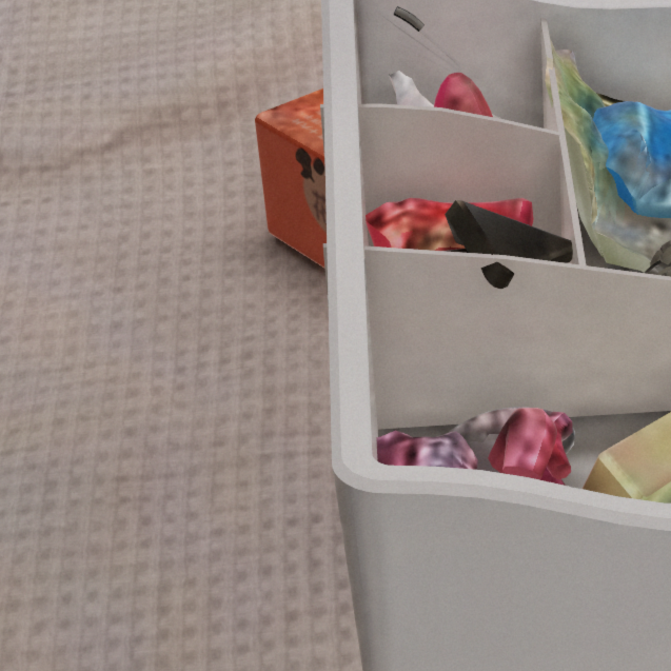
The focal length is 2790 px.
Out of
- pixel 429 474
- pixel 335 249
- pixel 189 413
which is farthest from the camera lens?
pixel 189 413

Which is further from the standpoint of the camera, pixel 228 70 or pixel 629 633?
pixel 228 70

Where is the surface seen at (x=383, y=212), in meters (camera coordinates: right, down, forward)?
(0.011, -0.029, 0.646)

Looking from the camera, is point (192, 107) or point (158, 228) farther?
point (192, 107)

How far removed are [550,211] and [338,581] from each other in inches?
9.60

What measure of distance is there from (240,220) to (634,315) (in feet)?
1.498

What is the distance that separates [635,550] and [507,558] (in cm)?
2.4

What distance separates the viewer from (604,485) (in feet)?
1.891

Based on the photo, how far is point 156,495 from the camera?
2.999 ft

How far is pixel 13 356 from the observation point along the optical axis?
0.984 metres

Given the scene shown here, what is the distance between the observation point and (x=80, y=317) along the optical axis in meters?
1.002

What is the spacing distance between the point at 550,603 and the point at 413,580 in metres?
0.027

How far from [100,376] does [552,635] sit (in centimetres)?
44.9

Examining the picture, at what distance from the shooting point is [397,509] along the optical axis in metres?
0.521

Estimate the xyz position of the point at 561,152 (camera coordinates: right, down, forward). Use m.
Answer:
(0.052, -0.042, 0.642)

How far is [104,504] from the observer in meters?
0.911

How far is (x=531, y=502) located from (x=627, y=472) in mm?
56

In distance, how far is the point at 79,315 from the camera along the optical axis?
1.003 m

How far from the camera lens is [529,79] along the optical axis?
70.5 centimetres

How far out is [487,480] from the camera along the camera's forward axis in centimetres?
52.2

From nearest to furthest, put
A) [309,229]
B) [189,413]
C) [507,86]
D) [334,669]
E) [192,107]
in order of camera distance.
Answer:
[507,86]
[334,669]
[189,413]
[309,229]
[192,107]

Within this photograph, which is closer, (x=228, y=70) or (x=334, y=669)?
(x=334, y=669)

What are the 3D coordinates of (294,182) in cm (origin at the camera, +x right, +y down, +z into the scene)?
(-1.5, -5.5, 100.4)
